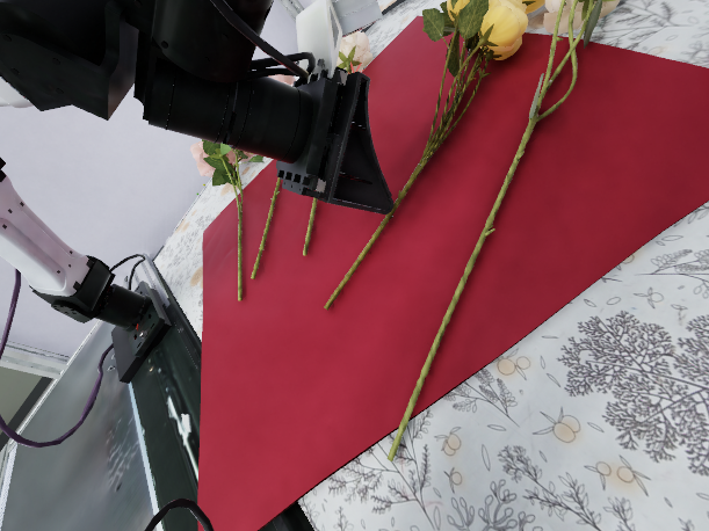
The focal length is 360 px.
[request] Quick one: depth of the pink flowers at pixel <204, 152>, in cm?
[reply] approx. 66.5 centimeters
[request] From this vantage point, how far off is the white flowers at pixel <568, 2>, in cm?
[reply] approx. 32.7 centimeters
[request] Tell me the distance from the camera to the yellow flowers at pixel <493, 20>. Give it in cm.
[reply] approx. 32.0 centimeters
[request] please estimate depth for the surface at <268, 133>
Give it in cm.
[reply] approx. 25.8 centimeters
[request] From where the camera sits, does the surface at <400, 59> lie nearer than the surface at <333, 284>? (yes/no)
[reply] no
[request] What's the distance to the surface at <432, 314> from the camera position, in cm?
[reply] approx. 28.9 centimeters
